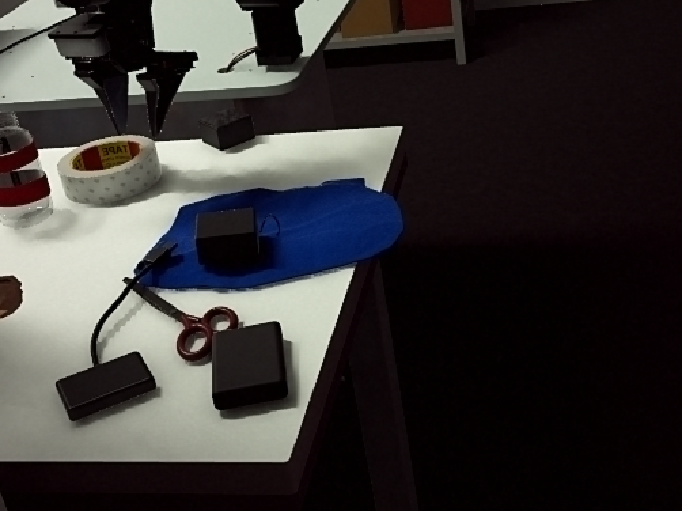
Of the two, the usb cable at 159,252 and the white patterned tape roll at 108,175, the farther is the white patterned tape roll.
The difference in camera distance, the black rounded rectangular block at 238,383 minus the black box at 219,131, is -44.6 cm.
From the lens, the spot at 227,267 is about 102.9 cm away.
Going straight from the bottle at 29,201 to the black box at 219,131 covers 24.0 cm.
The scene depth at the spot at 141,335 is 96.5 cm.
